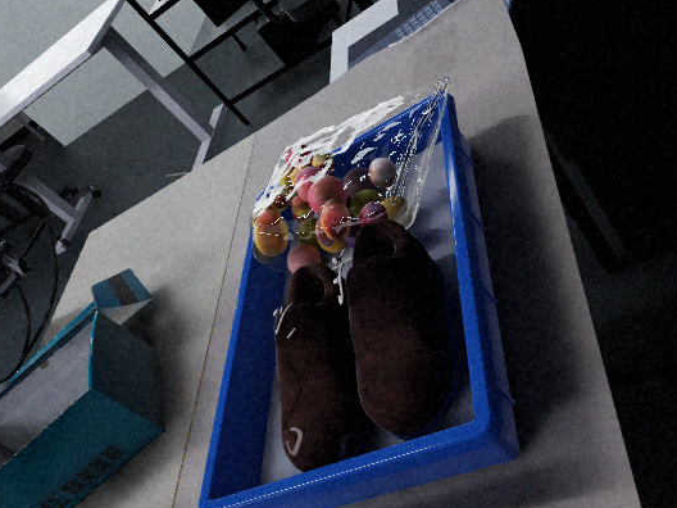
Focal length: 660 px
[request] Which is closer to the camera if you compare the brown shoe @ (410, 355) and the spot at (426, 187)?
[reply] Looks like the brown shoe @ (410, 355).
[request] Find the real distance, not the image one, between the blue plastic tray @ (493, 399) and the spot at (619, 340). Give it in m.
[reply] Roughly 1.026m in a straight line.
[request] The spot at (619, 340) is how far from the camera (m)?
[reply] Depth: 1.311m.
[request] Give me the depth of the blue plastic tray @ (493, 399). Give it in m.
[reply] It's about 0.399m away.
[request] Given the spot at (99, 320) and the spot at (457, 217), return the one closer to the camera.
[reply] The closer one is the spot at (457, 217).
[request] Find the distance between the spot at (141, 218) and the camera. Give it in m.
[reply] About 1.086m.
